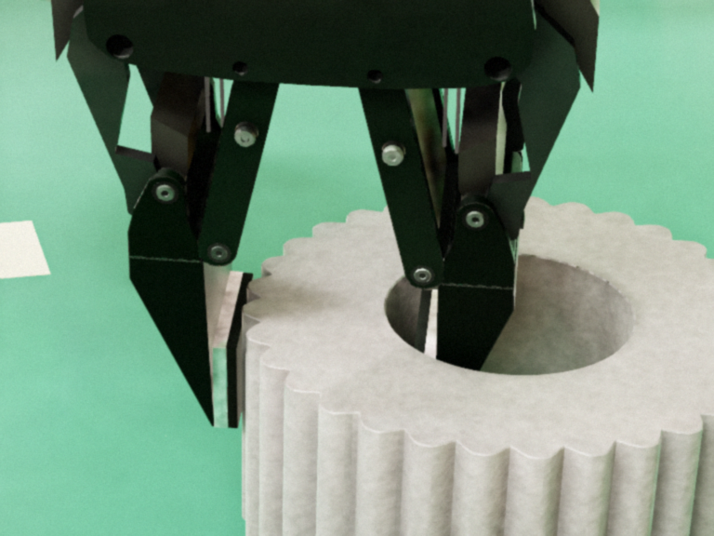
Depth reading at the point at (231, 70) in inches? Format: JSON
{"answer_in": 13.3}

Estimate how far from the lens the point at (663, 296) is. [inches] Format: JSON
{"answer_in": 16.4}

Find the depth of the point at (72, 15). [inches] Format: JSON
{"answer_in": 14.2}

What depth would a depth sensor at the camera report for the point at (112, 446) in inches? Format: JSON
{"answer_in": 18.7}

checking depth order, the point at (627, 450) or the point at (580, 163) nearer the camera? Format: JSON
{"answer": "point at (627, 450)"}

